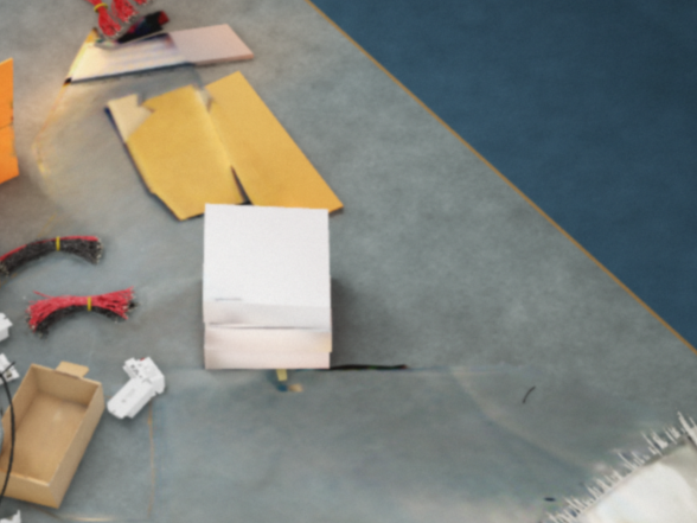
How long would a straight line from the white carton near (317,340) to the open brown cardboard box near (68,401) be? Roughly 43 cm.
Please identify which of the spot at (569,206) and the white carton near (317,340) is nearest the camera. Going with the white carton near (317,340).
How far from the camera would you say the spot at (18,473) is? Looks like 423 cm.
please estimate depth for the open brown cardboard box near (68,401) It's roughly 434 cm from the lens.
